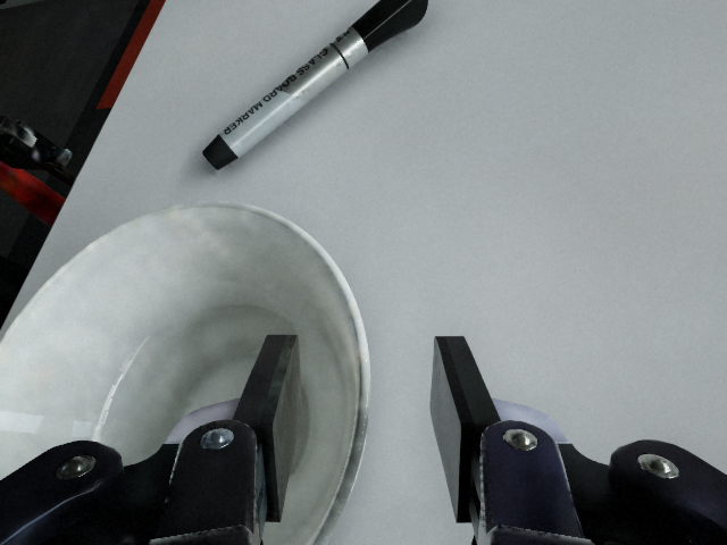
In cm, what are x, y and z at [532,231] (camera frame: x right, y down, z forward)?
(6.5, -1.6, 18.9)

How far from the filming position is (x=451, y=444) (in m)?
0.095

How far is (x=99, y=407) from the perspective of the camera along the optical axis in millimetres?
176

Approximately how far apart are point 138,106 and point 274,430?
279mm

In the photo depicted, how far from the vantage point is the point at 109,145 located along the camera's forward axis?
29.1 cm

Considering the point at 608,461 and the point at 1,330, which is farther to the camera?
the point at 1,330

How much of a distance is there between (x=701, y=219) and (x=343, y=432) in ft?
0.472

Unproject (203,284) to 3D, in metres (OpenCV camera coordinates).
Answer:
(-0.059, 0.004, 0.181)

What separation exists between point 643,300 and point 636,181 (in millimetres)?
49

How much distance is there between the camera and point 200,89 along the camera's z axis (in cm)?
28.9

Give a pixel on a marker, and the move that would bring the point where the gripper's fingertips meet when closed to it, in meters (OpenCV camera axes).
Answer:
(245,135), offset (-0.059, -0.093, 0.118)

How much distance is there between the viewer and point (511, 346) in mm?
172

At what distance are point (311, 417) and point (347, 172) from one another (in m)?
0.115

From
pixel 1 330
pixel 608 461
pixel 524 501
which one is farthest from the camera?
pixel 1 330

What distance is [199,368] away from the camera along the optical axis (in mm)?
188

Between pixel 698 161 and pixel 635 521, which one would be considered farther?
pixel 698 161

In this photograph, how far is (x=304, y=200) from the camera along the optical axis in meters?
0.229

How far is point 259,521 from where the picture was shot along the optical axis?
82mm
